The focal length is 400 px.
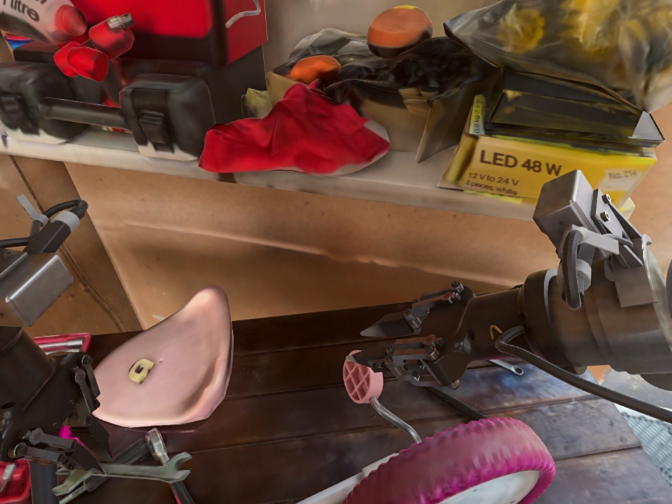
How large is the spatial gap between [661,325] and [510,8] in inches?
13.98

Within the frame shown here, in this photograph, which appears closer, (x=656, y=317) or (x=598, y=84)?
(x=656, y=317)

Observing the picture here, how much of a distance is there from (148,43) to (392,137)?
0.342 metres

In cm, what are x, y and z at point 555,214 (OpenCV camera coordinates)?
(11.9, -2.0, 21.9)

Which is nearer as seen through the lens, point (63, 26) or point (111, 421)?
point (63, 26)

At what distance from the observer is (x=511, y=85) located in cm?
42.6

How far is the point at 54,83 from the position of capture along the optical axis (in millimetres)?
559

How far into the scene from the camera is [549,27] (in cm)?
39.8

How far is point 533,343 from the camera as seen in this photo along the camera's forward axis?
263 mm

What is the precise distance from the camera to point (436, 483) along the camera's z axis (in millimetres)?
326

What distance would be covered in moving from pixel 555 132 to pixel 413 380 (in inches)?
12.04

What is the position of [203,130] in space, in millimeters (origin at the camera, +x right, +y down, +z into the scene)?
(-177, -163, 542)

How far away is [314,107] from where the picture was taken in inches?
19.43

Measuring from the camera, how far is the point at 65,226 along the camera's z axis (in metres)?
0.261

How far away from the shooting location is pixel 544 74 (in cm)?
43.3

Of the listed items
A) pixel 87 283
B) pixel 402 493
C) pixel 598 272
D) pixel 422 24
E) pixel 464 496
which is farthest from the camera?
pixel 87 283

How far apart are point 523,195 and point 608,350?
0.281 m
